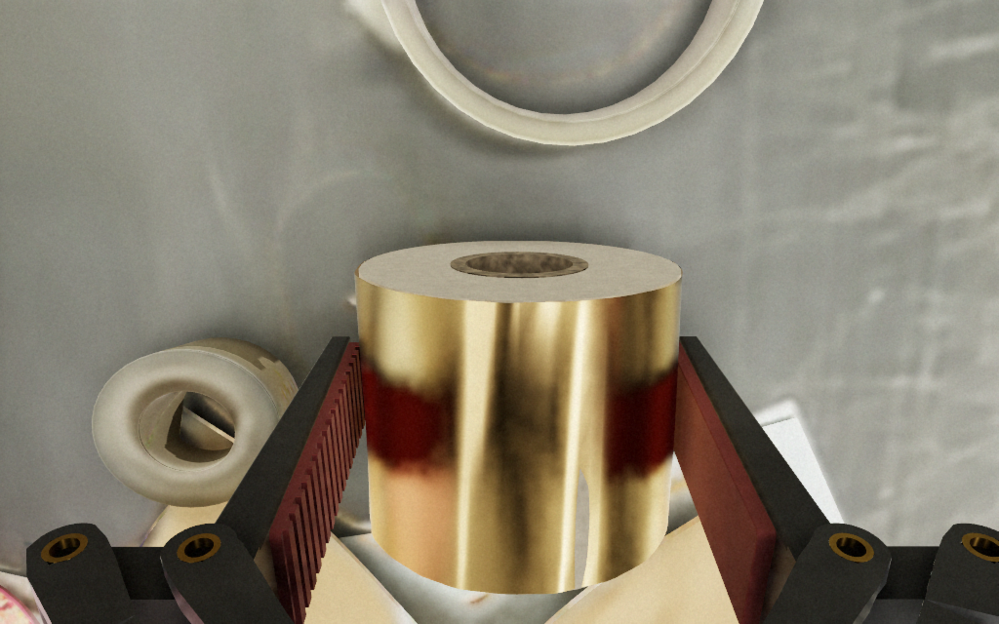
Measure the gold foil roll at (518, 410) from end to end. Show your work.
Actual span ≈ 8.4 cm
Opposite edges: (518, 241), (518, 594)
Span in the image = 594 − 241 = 353 px
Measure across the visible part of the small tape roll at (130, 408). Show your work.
Actual span ≈ 4.6 cm
Opposite edges: (135, 492), (232, 338)
Span in the image = √((232 − 135)² + (492 − 338)²) = 182 px
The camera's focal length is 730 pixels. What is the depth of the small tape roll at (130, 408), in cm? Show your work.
Depth = focal length × actual span / span in the image = 730 × 4.6 / 182 = 18.5 cm
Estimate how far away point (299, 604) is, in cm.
12.4
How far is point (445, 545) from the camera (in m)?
0.15
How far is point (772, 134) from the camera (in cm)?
19.7
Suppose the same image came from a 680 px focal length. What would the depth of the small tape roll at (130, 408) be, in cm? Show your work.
Depth = focal length × actual span / span in the image = 680 × 4.6 / 182 = 17.2 cm
